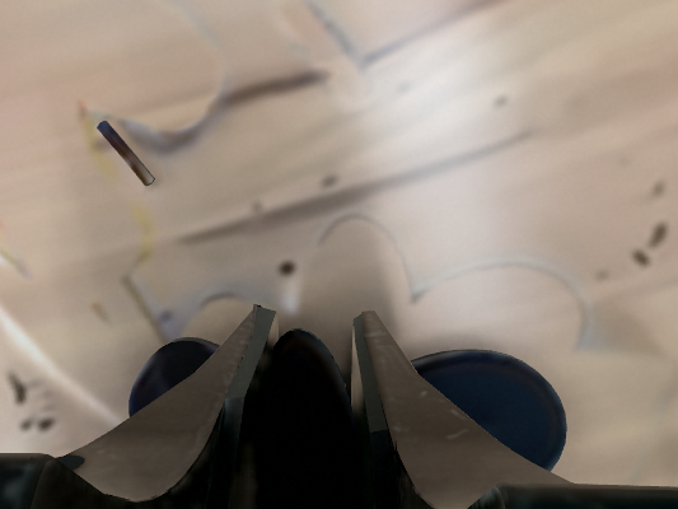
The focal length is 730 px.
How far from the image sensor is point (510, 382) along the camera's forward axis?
0.462 feet

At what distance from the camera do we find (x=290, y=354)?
0.465 ft

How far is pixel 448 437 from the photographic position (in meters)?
0.088

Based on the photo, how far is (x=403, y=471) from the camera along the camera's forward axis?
77mm

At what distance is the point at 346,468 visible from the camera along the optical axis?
5.45 inches

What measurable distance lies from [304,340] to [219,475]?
2.04 inches

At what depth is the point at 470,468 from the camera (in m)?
0.077

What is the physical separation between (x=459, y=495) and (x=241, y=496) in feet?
0.140

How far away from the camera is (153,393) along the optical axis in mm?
148

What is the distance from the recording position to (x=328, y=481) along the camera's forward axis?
13.9cm

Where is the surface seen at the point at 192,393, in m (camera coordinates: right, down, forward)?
(-0.020, 0.019, 0.101)

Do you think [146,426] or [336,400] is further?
[336,400]

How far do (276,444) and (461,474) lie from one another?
7.3cm

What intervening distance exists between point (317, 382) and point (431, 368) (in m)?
0.023

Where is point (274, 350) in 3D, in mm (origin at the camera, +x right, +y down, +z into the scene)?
(-13, 19, 143)

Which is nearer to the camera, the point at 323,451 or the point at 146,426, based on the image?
the point at 146,426

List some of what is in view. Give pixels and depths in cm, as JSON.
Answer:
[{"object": "small dark rod", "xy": [131, 159], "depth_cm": 15.4}]
